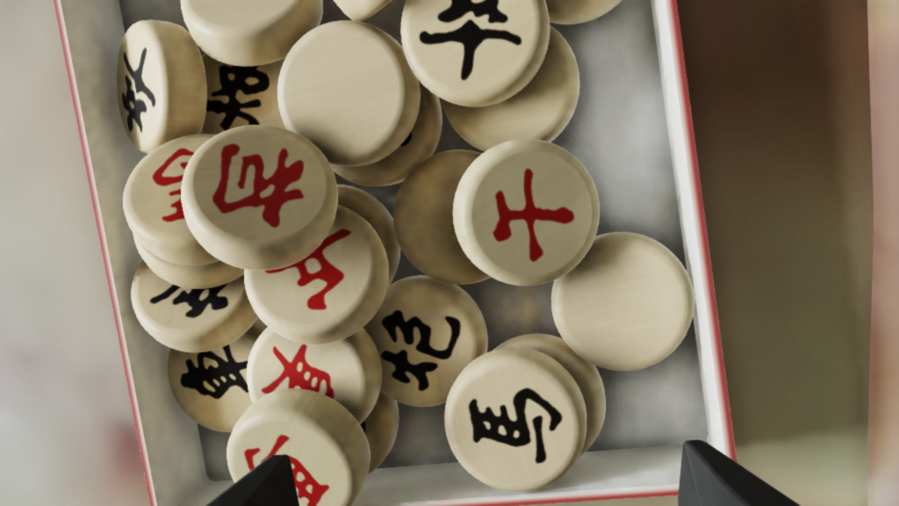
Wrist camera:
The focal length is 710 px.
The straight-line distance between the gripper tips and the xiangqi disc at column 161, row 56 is 7.2 in.
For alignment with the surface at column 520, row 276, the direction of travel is right.
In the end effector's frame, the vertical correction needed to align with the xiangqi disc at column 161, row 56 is 1.7 in up.
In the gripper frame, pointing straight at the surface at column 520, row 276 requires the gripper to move down.
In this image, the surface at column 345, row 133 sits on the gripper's left.
